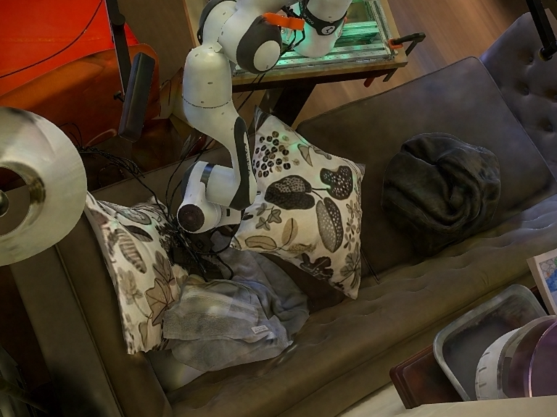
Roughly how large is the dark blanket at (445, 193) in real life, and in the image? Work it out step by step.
Physical size ≈ 36.6 cm
Edge pixels: (412, 137), (469, 234)
Apparent size = √((469 - 412)² + (234 - 137)²) = 113 px
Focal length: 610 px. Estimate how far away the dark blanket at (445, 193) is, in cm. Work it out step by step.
Depth = focal length × physical size / apparent size = 610 × 36.6 / 113 = 197.6 cm
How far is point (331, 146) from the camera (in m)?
2.041
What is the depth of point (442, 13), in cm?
295.5
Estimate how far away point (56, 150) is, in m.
1.095
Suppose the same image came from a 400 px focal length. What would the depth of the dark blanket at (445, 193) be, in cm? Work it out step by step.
Depth = focal length × physical size / apparent size = 400 × 36.6 / 113 = 129.6 cm
